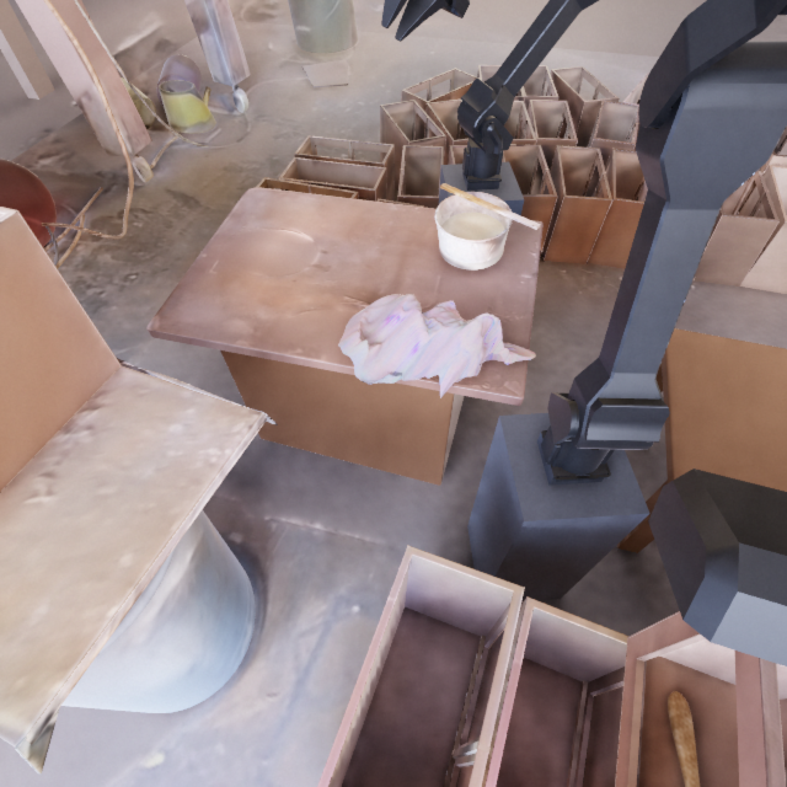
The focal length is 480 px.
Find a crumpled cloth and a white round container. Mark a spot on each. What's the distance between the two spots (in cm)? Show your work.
Crumpled cloth: at (381, 352), depth: about 63.2 cm
White round container: at (465, 244), depth: about 71.6 cm
Offset in the image plane: about 21.0 cm
Depth offset = 71.6 - 63.2 = 8.4 cm
Straight-line distance = sqrt(offset in the image plane^2 + depth offset^2) = sqrt(21.0^2 + 8.4^2) = 22.6 cm
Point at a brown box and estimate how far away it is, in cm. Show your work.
Pixel: (574, 245)
Edges: (573, 263), (584, 147)
Size in the image = sqrt((584 - 573)^2 + (263 - 147)^2) = 117 px
Actual size: about 33.6 cm
Depth = focal length * actual size / size in the image = 480 * 33.6 / 117 = 137.8 cm
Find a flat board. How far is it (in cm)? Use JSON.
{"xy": [146, 467], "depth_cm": 47.4}
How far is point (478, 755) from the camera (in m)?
0.387
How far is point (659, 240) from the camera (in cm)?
34.1
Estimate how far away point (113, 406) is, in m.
0.522
